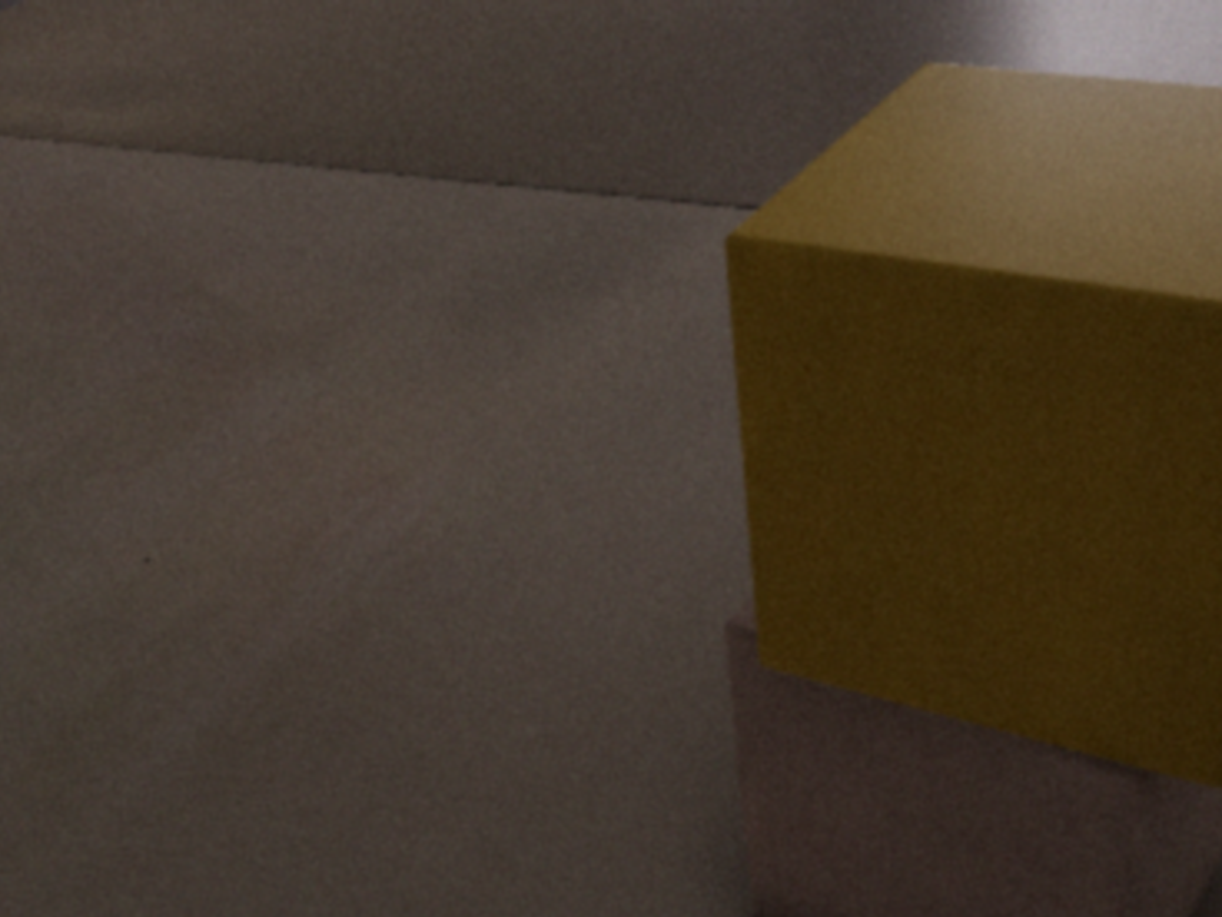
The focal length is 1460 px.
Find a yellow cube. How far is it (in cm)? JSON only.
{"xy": [967, 264], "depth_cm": 14.5}
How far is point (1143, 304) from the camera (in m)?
0.138
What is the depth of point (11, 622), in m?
0.315
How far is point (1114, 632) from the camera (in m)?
0.162
